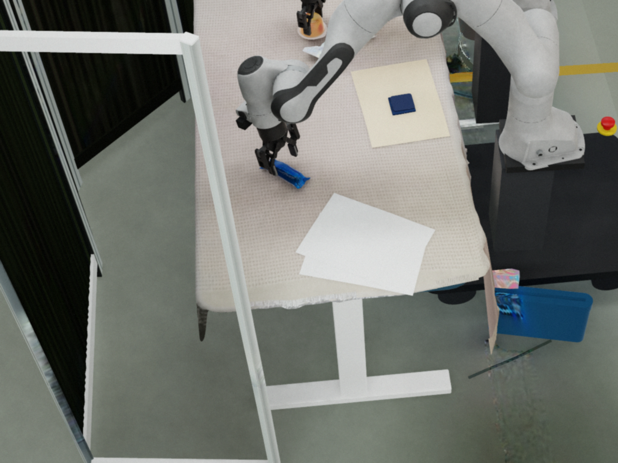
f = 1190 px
* **the white paper sheets physical width (metres):** 0.30
* **the cream paper sheet at (420, 78) depth (metres):** 3.37
* **the white paper sheets camera distance (metres):** 3.04
* **the blue snack packet range from camera (metres):** 3.15
* **width of the cream paper sheet at (420, 78) (metres):** 0.22
